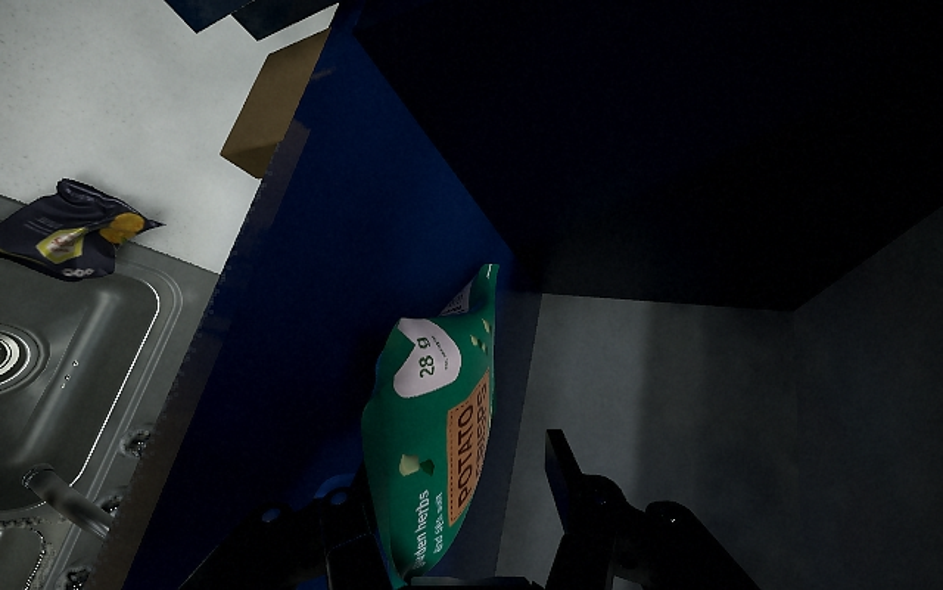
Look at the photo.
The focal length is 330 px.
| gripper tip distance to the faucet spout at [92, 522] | 43.0 centimeters. |
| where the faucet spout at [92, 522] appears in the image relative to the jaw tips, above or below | Below. |
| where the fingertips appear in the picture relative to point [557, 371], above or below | Below. |
